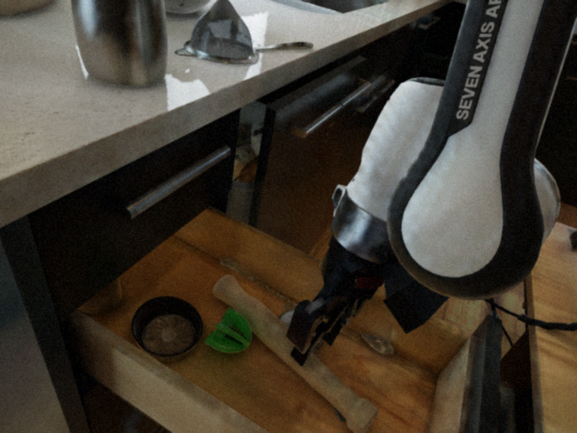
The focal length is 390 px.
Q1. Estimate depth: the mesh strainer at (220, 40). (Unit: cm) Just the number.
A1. 50.9

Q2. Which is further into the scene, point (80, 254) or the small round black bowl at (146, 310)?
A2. small round black bowl at (146, 310)

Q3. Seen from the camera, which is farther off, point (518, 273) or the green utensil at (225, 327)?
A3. green utensil at (225, 327)

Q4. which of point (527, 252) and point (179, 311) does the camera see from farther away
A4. point (179, 311)

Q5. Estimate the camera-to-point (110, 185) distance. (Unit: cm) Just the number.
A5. 37.6

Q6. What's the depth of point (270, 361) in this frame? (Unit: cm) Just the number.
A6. 53.8

